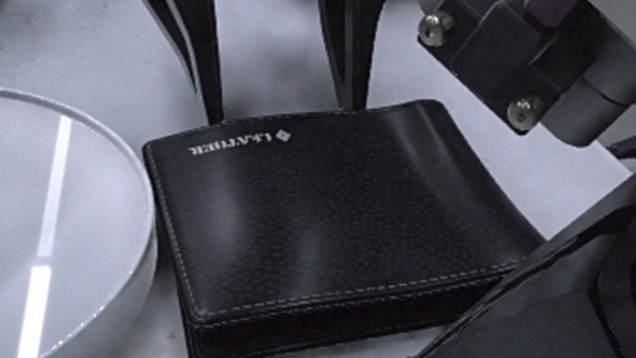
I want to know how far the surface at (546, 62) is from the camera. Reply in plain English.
Looks like 11.6 cm.
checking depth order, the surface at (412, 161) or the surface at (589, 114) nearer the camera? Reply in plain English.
Closer: the surface at (589, 114)
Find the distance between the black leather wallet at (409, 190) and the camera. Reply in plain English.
Looks like 26.2 cm.
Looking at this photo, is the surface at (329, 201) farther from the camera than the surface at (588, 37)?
yep
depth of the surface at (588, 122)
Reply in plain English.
About 13.3 cm.
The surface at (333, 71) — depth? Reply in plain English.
Roughly 33.5 cm.
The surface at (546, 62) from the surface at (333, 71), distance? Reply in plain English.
Straight line: 22.2 cm.
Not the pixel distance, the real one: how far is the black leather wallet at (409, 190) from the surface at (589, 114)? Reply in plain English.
Close to 13.2 cm.
